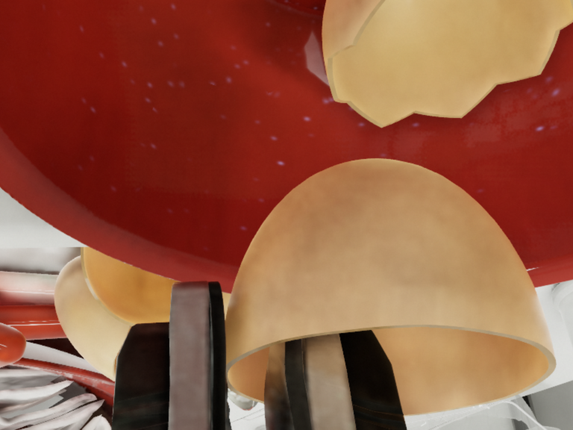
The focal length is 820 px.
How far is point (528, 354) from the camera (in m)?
0.12
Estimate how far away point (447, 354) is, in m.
0.13
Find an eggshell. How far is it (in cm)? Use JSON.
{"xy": [484, 340], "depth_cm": 12.5}
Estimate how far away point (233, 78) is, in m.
0.19
